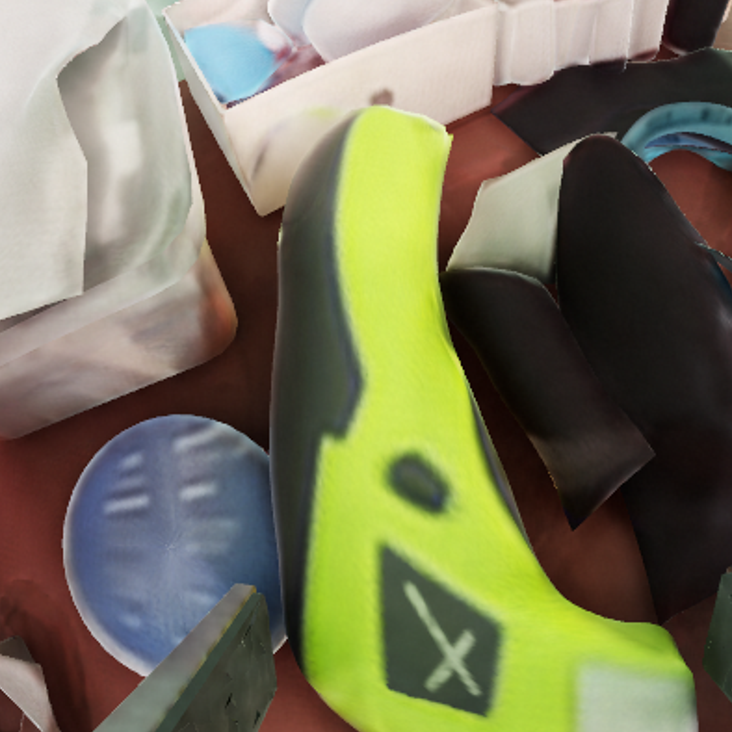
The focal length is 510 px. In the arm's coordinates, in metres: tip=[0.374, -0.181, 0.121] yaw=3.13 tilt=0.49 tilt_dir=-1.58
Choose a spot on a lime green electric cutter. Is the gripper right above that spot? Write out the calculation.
Lime green electric cutter: pixel (357, 450)
Spot straight below the gripper: (489, 638)
Offset right in the image ~ -0.026 m
Offset up in the image ~ 0.039 m
Image right, in the arm's axes = (cos(yaw), sin(yaw)) = (cos(3.13), sin(3.13)) = (-1.000, 0.012)
Image up, in the arm's axes = (-sin(yaw), cos(yaw)) = (-0.012, -1.000)
Move = offset right * image right + offset up * image up = -0.026 * (-1.000, 0.012) + 0.039 * (-0.012, -1.000) = (0.026, -0.039) m
Target = tip + move = (0.374, -0.181) + (0.026, -0.039) = (0.400, -0.220) m
Length of the move = sqrt(0.026**2 + (-0.039)**2) = 0.047 m
Lined up (within 0.02 m)? 0.047 >= 0.02, so no
